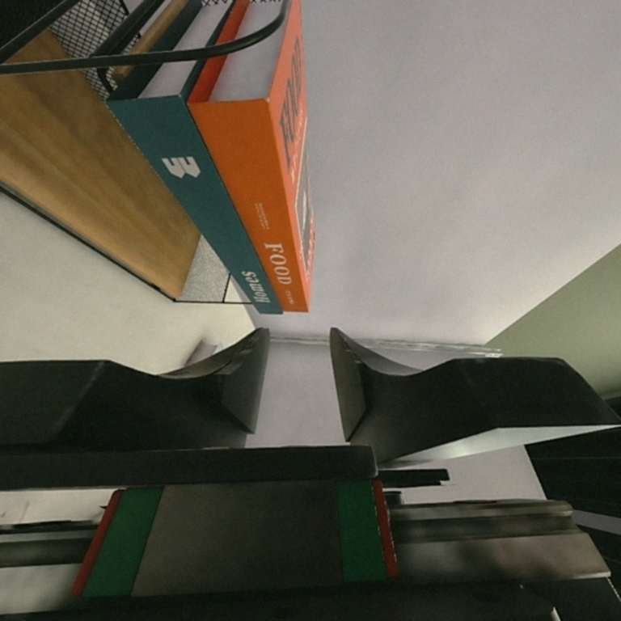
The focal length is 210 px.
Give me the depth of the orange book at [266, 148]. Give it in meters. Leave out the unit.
0.121
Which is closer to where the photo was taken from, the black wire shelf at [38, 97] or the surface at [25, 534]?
surface at [25, 534]
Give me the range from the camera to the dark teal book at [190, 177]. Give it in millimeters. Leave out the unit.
138
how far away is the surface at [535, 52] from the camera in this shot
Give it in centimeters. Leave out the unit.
27.9
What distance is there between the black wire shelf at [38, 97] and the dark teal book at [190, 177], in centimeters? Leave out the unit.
20.5
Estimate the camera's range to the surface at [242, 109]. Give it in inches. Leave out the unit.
4.1
